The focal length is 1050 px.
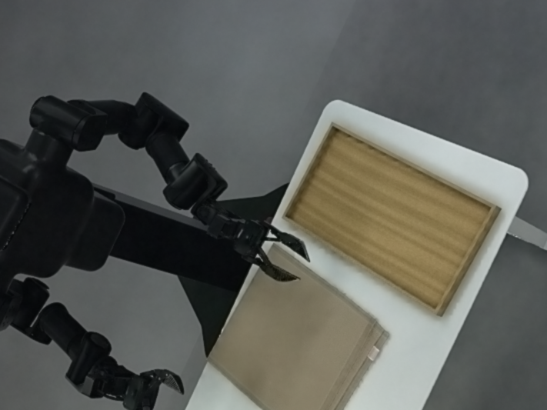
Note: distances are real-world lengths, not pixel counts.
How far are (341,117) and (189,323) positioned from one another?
4.675 ft

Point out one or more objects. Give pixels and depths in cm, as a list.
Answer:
- wooden tray wall (330, 245): 242.1 cm
- brown towel (267, 336): 249.3 cm

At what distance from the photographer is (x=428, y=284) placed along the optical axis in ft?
7.402

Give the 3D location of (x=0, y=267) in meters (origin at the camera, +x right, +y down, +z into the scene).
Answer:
(-0.601, 0.137, 2.299)

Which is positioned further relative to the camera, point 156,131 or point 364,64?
point 364,64

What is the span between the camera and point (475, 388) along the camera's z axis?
3.003 meters

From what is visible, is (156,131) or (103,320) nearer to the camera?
(156,131)

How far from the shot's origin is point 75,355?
2503 millimetres

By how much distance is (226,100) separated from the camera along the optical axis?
3.887m

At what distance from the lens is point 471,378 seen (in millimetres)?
3018

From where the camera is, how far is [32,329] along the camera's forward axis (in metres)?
2.614

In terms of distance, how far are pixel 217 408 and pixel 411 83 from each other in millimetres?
1368

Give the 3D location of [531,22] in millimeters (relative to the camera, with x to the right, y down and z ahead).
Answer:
(776, -549, 3196)

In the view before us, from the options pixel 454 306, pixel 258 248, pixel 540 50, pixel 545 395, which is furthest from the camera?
pixel 540 50

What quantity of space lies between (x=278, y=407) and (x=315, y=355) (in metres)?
0.153

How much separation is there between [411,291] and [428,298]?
4.3 centimetres

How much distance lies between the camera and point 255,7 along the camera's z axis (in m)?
3.919

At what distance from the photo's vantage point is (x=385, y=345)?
2293mm
